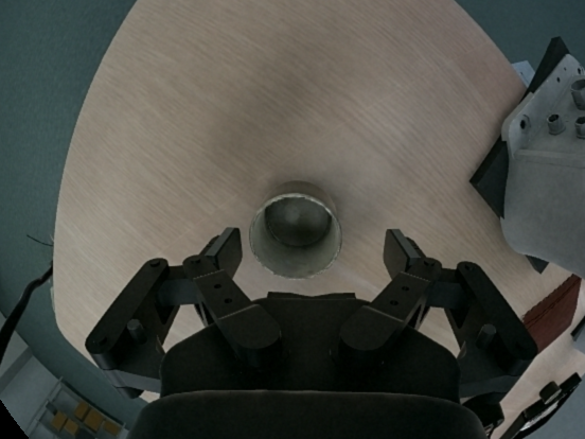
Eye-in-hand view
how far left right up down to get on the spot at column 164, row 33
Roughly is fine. Left by 12 centimetres, up by 15 centimetres
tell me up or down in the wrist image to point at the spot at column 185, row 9 Up
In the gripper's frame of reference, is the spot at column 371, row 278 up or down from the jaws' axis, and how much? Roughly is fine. Down by 6 centimetres
